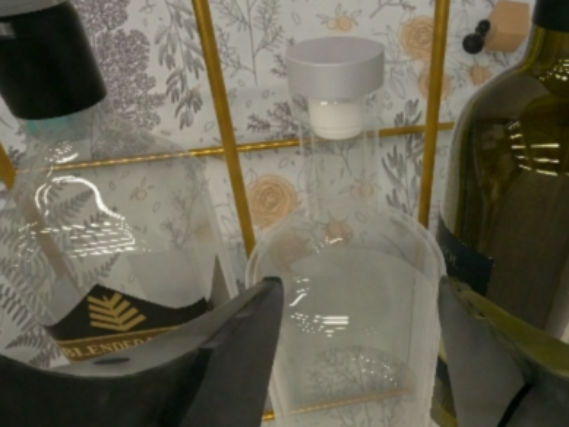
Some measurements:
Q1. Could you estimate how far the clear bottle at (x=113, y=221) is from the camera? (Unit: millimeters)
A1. Approx. 146mm.

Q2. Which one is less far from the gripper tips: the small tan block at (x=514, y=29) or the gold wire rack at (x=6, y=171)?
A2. The gold wire rack.

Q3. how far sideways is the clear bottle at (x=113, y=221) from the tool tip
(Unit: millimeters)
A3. 81mm left.

